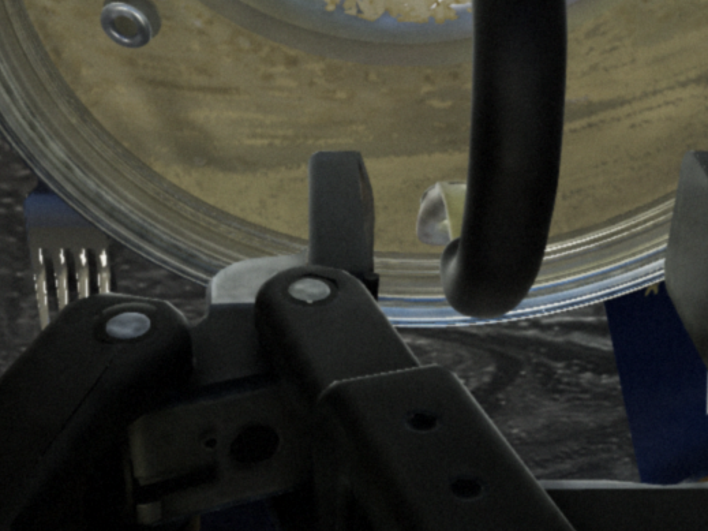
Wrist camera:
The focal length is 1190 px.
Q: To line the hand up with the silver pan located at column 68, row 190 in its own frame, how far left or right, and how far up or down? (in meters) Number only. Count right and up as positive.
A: -0.076, -0.024
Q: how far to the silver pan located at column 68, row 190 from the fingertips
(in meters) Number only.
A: 0.097
